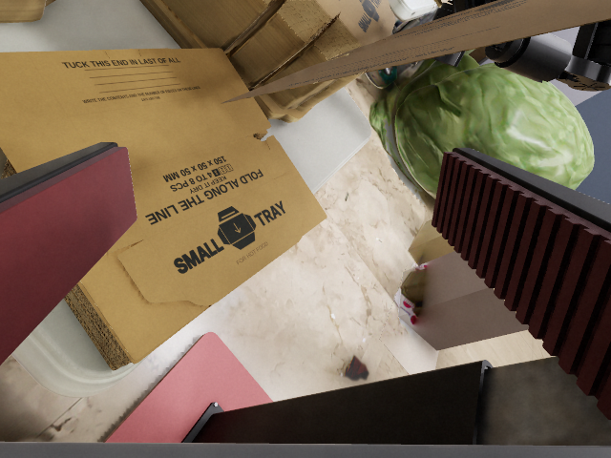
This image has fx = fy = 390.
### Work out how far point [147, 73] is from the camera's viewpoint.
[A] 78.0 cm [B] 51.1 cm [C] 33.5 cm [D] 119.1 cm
[C] 33.5 cm

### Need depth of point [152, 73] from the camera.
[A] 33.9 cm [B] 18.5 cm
[A] 33.9 cm

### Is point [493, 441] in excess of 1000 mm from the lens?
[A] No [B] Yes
[A] No

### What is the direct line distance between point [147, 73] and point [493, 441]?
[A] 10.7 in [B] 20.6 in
[B] 20.6 in

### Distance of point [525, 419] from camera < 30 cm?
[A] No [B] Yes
[A] No

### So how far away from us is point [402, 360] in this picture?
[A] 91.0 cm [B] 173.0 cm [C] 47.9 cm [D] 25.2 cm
[B] 173.0 cm

